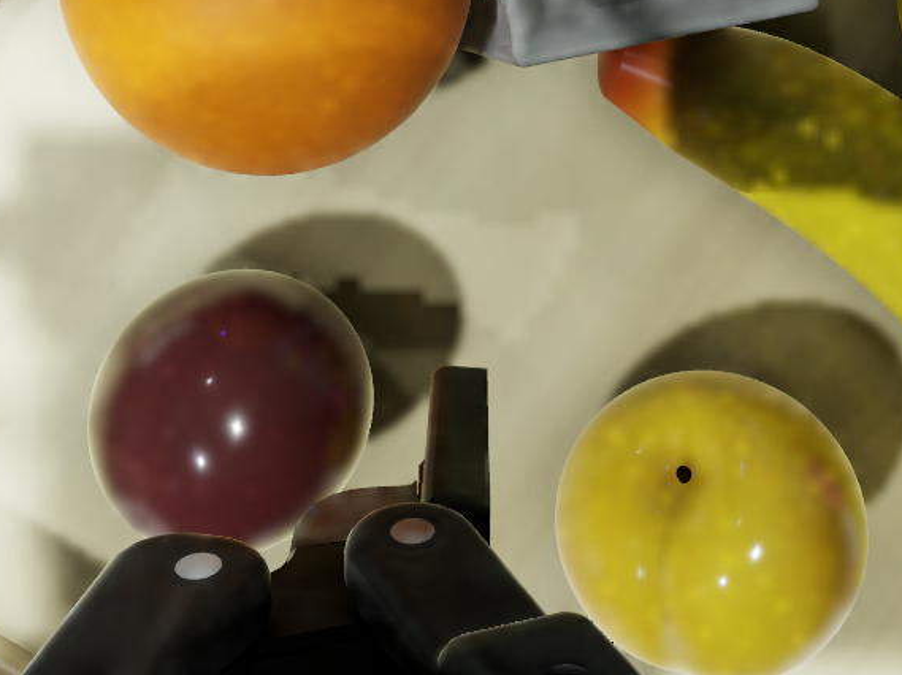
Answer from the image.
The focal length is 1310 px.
> the yellow apple less than 5 cm from the end effector fingertips
no
> Robot, how far are your fingertips from the orange fruit, in cm? Tell me briefly.
Estimated at 8.9 cm.
> what in-plane offset gets the end effector aligned with the dark red plum in the wrist cam view
[cm] Tell me briefly.
7.9 cm left and 2.7 cm down.
> What is the two-direction offset between the gripper axis and the surface at [127, 137], in cm? Answer in a sentence.
It needs 10.0 cm left and 1.4 cm up.
> If the end effector travels 9 cm straight along where it's pointed, does it stop short of the dark red plum?
no
